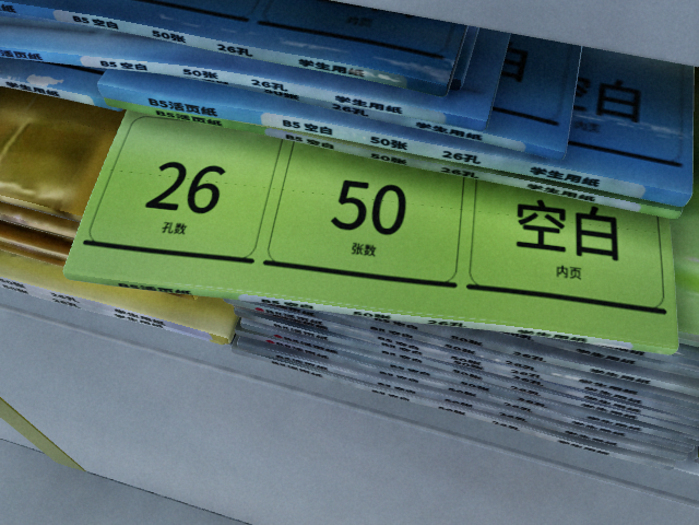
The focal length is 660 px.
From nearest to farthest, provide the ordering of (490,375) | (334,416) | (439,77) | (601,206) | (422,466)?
(439,77) < (601,206) < (490,375) < (334,416) < (422,466)

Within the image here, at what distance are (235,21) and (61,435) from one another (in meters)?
0.44

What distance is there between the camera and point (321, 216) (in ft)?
0.68

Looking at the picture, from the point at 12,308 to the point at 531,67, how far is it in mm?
264

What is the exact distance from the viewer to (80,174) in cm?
22.9

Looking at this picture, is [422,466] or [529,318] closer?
[529,318]

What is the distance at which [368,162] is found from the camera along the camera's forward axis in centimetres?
21.7

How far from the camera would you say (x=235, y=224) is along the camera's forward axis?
0.677 ft

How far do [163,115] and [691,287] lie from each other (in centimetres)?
17.8

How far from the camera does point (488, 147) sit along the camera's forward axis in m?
0.20

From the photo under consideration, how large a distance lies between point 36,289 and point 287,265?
0.479 feet

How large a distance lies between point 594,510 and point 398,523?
0.17m

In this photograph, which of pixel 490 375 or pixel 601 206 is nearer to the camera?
pixel 601 206

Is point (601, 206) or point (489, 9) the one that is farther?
point (601, 206)

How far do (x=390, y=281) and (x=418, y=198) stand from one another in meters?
0.03

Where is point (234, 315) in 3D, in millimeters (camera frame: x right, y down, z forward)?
(-48, 22, 277)

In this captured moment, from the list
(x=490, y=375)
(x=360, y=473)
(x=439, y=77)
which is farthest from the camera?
(x=360, y=473)

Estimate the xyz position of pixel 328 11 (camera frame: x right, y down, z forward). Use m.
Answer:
(-0.006, -0.076, 0.200)

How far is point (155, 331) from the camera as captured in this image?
297mm

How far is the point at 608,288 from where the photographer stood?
194 millimetres

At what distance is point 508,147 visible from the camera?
0.646ft

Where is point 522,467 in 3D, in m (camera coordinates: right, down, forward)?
(0.076, 0.090, 0.291)

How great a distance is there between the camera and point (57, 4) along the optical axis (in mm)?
206
